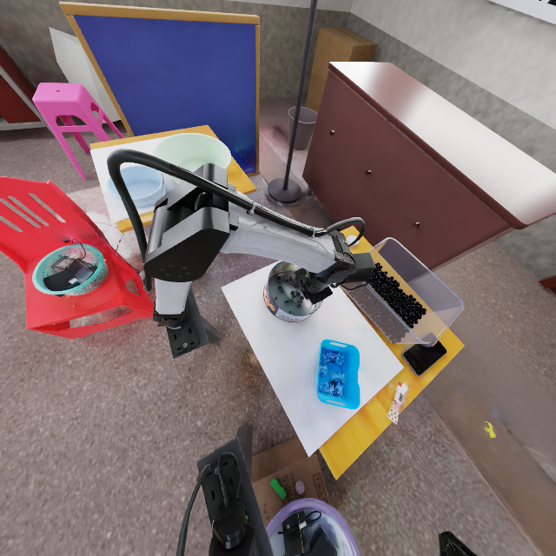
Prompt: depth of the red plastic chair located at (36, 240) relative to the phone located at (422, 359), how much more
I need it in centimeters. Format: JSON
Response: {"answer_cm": 22.2}

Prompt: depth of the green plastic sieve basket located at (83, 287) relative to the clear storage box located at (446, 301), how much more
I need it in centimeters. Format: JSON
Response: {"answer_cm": 16.5}

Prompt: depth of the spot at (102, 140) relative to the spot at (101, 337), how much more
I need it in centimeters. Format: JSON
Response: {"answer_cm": 33.3}

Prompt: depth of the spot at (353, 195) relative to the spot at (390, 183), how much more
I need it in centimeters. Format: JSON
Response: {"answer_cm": 22.5}

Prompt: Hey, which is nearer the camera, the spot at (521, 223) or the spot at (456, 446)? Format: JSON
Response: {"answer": "spot at (521, 223)"}

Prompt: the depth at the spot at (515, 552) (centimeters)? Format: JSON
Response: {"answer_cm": 75.3}

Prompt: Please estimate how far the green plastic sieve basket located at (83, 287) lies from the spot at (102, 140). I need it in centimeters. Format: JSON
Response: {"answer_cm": 124.6}

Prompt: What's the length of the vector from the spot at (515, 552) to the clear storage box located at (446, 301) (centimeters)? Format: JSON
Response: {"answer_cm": 117.8}

